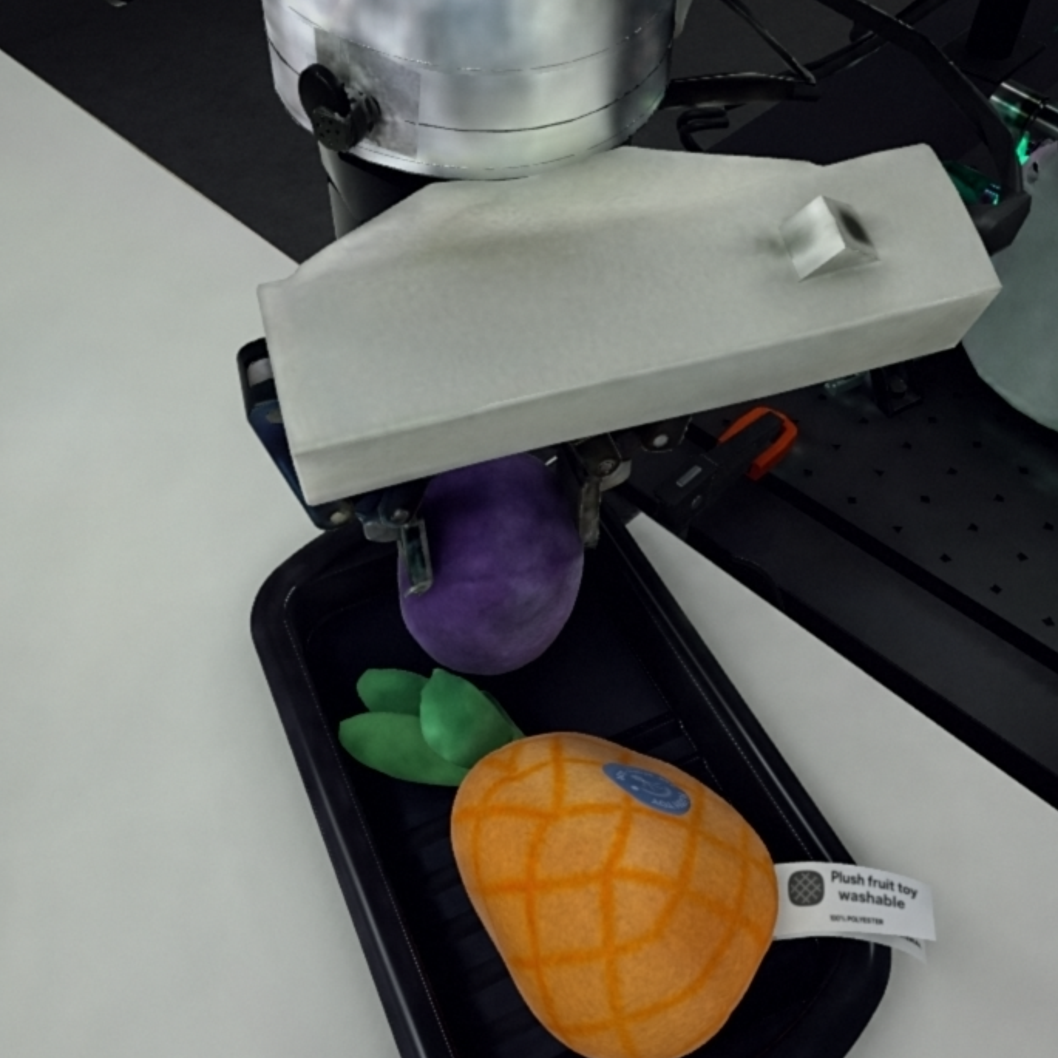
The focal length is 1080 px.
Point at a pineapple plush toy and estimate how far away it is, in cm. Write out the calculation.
Location: (654, 938)
Endpoints: (546, 1027), (669, 764)
Apparent size = sqrt((669 - 546)^2 + (1027 - 764)^2) = 290 px
Real size: about 8.0 cm
Depth = focal length * real size / apparent size = 1080 * 8.0 / 290 = 29.8 cm
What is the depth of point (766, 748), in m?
0.373
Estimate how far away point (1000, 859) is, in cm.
37.7
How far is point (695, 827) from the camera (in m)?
0.303
